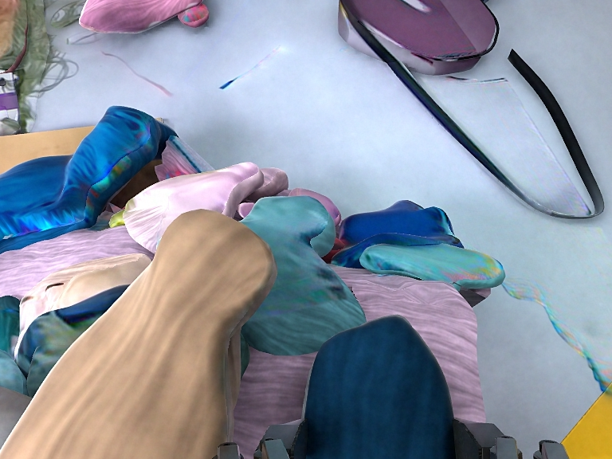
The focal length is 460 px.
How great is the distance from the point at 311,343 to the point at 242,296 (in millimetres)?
73

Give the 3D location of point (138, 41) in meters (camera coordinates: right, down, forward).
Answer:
(-0.224, -0.254, 0.645)

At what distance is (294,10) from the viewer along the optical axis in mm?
669

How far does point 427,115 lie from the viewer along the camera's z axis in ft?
1.96

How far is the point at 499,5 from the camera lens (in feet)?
2.22

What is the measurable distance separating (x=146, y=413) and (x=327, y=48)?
1.863ft

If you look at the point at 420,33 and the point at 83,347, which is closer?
the point at 83,347

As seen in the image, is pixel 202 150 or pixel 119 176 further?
pixel 202 150

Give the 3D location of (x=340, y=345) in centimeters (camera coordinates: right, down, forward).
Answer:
(1.7, 5.4, 21.7)

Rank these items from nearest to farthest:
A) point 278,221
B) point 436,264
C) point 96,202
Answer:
point 278,221
point 436,264
point 96,202

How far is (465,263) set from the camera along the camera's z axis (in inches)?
13.95

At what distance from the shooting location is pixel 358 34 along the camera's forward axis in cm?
61.4

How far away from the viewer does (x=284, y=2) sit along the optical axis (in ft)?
2.22

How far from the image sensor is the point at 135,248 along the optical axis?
0.37 metres

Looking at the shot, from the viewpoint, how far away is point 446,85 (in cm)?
61.7

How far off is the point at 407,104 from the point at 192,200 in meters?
0.35

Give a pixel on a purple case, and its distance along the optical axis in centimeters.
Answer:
(418, 49), 59.0 centimeters

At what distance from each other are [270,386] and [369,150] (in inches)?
15.26
